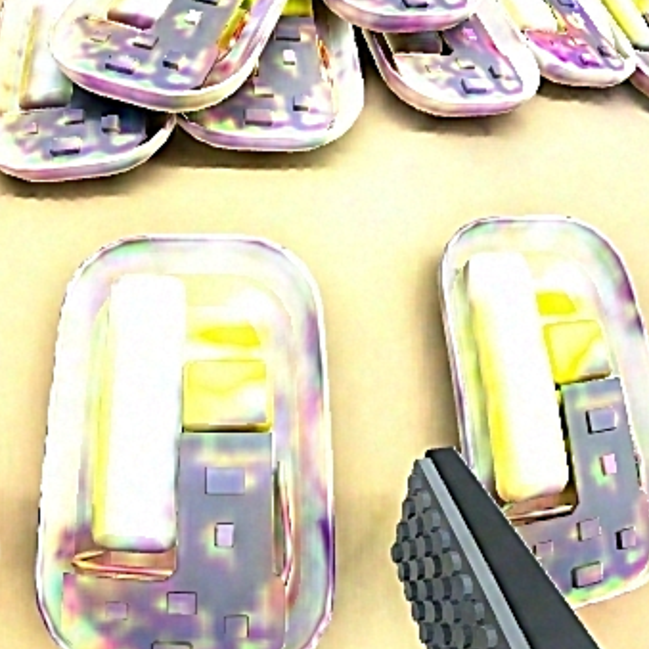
<question>I want to know how far the casing at (558, 360) is from the camera. I need it in metres.</question>
<answer>Depth: 0.123 m.</answer>
<question>Identify whichever of the point at (180, 226) and the point at (577, 203) lies farther from the camera.</question>
<answer>The point at (577, 203) is deeper.</answer>
<question>When you look at this photo, can you tell me which of the two, the point at (401, 272) or the point at (6, 418), is positioned farther away from the camera that took it?</question>
<answer>That would be the point at (401, 272).</answer>
<question>distance from the point at (58, 450) to the casing at (558, 360), in metres?</question>
<answer>Straight line: 0.104 m.</answer>
